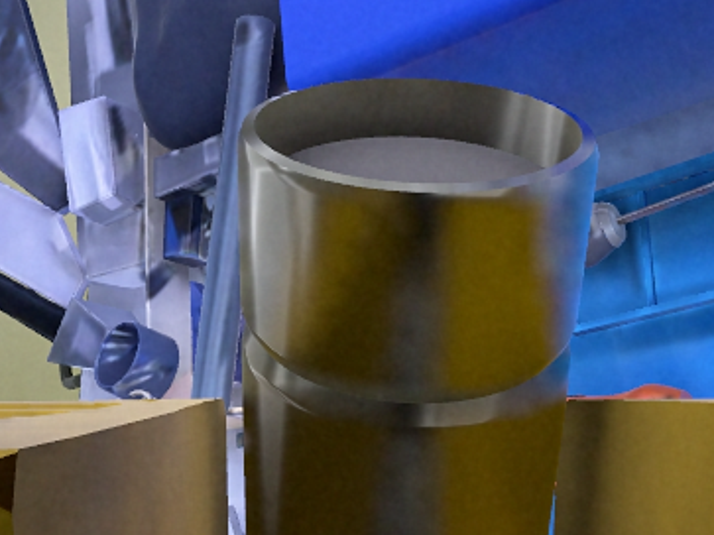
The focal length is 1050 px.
Give me the difference in range between the grey striped screwdriver at (608, 233) and the metal cylinder at (398, 307), the first being farther. I need it in metres. Round it. Answer: 0.27 m
Which one is deeper in the image, point (608, 118) or the small white box at (105, 158)? Answer: the small white box at (105, 158)
Point (203, 252) closer than 1 m to the lens? (yes/no) Answer: yes
Measure the metal cylinder at (398, 307) to the small white box at (105, 158), straight line. I need it in metres. Round it. Answer: 0.42 m
I need the actual distance from point (608, 118) to the grey striped screwdriver at (608, 233), not the on-screen one. I need it in metres. Round it. Answer: 0.03 m
Depth of point (585, 215) from the viewer? I need it in metres. Round it. Answer: 0.06 m
